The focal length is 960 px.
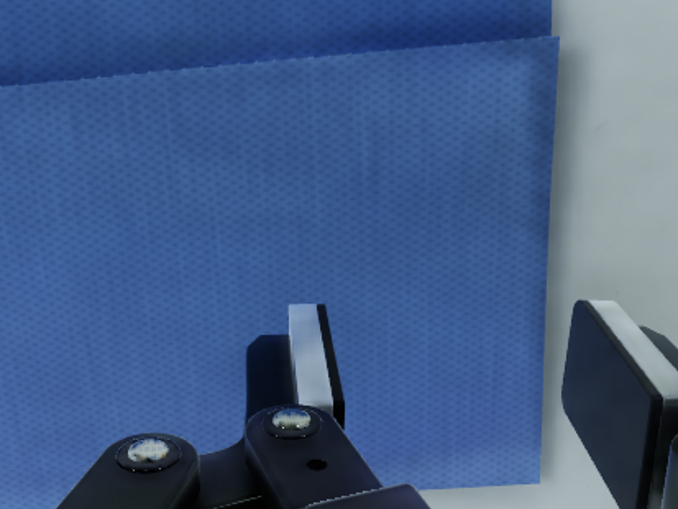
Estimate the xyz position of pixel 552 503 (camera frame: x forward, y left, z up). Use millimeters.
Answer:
(247, -54, -64)

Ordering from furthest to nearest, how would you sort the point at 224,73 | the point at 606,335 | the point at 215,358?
the point at 215,358
the point at 224,73
the point at 606,335

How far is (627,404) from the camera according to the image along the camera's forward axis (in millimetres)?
142

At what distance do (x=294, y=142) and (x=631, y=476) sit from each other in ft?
0.329

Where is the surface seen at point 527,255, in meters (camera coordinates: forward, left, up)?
(0.218, -0.042, 0.000)

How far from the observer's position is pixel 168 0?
0.196 m

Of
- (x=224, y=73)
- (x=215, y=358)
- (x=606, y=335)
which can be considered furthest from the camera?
(x=215, y=358)

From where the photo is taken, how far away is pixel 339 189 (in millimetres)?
209

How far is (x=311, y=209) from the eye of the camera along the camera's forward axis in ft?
0.690

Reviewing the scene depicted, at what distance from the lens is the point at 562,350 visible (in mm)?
232

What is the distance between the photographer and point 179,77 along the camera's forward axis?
0.654 feet

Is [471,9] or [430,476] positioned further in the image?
[430,476]

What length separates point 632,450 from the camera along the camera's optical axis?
14.0cm

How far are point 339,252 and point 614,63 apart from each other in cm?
7.2

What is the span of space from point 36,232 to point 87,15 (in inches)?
1.89

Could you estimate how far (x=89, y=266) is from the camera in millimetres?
211

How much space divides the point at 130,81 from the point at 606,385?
11.3 centimetres

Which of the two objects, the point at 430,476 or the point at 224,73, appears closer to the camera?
the point at 224,73

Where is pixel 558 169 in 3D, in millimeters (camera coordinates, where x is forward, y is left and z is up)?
(216, -49, 19)

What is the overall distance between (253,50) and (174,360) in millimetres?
73

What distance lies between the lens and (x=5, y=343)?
21.7 centimetres

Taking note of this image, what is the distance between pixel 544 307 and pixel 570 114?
4.4 centimetres

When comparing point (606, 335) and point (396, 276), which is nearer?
point (606, 335)
